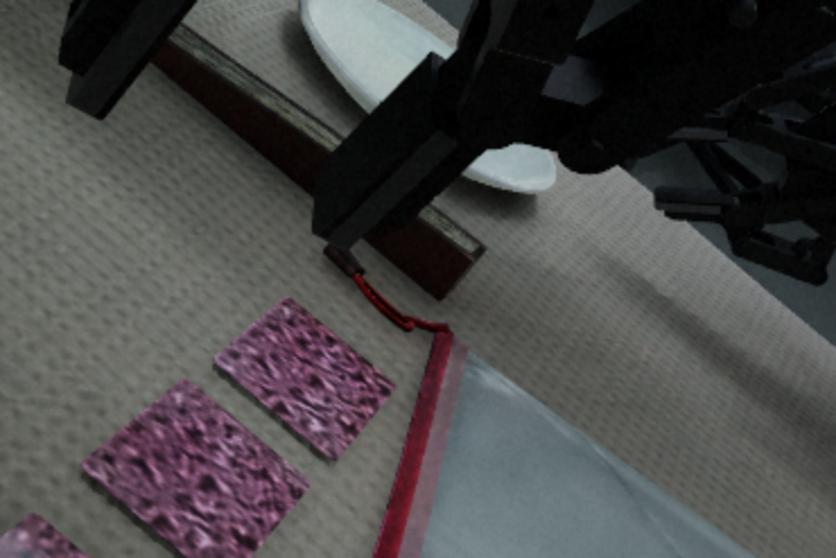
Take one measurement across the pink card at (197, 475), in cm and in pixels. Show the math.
True size ≈ 5.8 cm
Edges: (131, 420), (268, 536)
Size in pixels = √((268 − 131)² + (536 − 420)²) = 180 px
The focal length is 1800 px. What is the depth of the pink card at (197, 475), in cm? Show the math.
Depth = focal length × true size ÷ size in pixels = 1800 × 5.8 ÷ 180 = 58.0 cm
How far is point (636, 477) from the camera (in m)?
0.811
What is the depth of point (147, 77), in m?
0.825
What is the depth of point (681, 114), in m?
0.319
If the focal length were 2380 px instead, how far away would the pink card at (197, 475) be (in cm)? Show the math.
Depth = focal length × true size ÷ size in pixels = 2380 × 5.8 ÷ 180 = 76.7 cm
